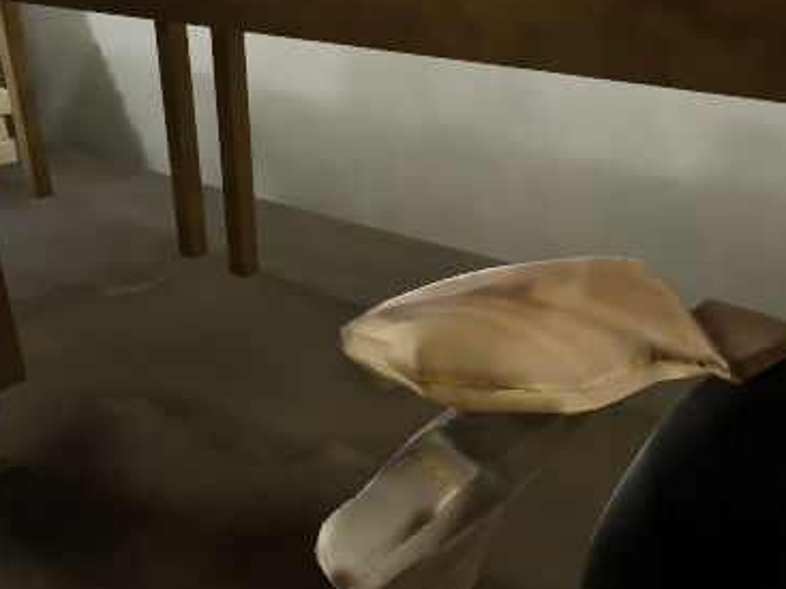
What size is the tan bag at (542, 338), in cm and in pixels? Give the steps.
True size ≈ 13.0 cm
Opposite edges: (353, 360), (767, 314)
Size in the image = sqrt((767 - 353)^2 + (360 - 314)^2) = 417 px
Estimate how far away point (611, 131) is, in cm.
180.4
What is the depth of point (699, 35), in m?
0.41
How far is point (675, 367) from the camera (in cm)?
17.0
